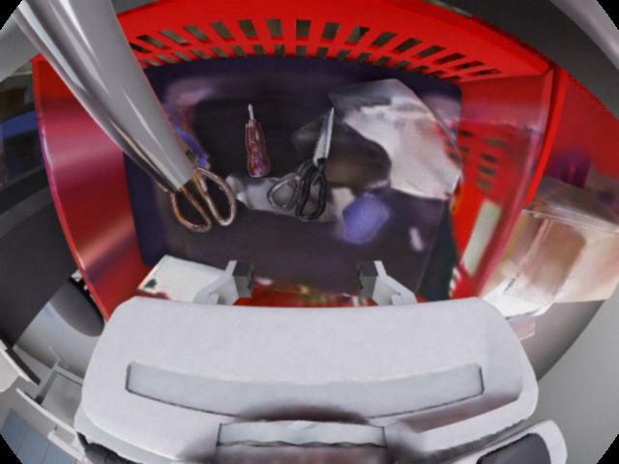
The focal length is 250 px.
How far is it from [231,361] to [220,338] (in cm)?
1.2

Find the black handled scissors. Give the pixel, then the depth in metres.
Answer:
(319,156), 0.329 metres

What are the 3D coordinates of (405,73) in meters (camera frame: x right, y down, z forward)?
(0.141, -0.232, 0.305)

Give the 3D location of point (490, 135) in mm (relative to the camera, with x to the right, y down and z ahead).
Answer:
(250, -133, 271)

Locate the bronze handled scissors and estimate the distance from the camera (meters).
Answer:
(199, 176), 0.337 meters

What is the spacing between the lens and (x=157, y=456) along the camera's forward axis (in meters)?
0.06

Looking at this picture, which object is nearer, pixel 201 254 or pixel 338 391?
pixel 338 391

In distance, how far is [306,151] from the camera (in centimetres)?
35.1

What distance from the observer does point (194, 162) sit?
33.0cm

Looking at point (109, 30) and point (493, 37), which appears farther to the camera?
point (493, 37)

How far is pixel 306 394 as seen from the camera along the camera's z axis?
0.08 m

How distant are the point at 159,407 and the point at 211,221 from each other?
0.33 meters

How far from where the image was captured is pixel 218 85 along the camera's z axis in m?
0.32

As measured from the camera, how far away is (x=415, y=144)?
0.32 m

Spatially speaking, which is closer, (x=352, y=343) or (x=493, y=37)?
(x=352, y=343)

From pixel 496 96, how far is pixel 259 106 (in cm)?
33.6

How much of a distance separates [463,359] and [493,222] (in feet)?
0.91

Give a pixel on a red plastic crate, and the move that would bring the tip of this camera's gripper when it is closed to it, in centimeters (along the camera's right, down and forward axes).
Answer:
[476,223], offset (24.4, -3.5, 15.0)

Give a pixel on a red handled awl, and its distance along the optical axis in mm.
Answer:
(258,153), 310 mm

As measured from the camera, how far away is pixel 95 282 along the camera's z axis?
292 mm

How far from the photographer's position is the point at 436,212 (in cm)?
39.5
